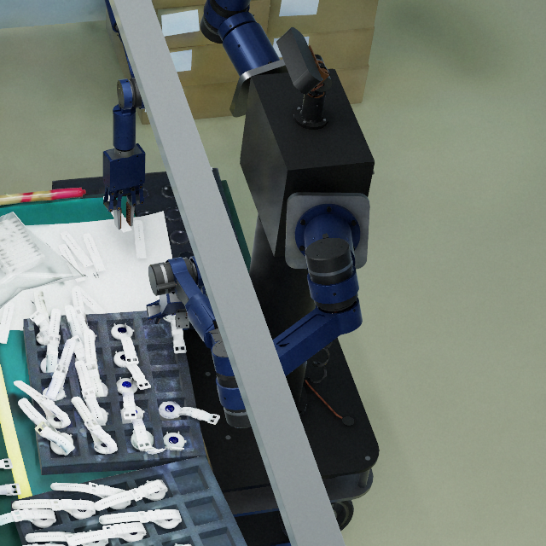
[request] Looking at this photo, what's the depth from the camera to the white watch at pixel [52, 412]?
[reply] 407 cm
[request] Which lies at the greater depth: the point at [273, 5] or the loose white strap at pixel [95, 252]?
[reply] the point at [273, 5]
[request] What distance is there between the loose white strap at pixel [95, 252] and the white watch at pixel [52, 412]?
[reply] 51 cm
